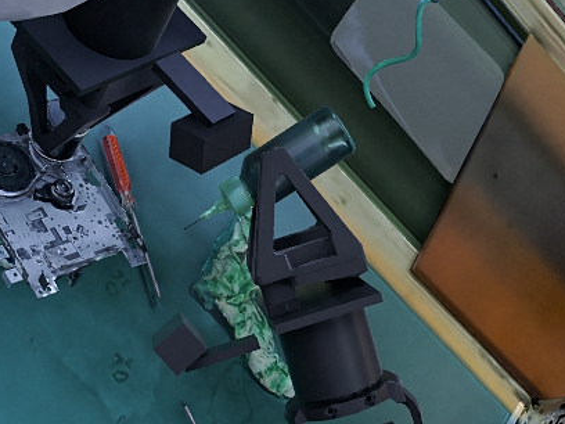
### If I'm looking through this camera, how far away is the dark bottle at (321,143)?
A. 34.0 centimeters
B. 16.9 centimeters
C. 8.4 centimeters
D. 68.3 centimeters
D

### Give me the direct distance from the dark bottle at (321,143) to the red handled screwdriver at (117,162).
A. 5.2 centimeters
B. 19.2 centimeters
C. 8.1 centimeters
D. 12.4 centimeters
B

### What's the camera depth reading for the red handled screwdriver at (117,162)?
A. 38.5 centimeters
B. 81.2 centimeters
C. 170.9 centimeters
B

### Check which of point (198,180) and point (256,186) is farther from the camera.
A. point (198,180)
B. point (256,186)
A

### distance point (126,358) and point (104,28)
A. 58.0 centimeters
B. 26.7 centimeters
B

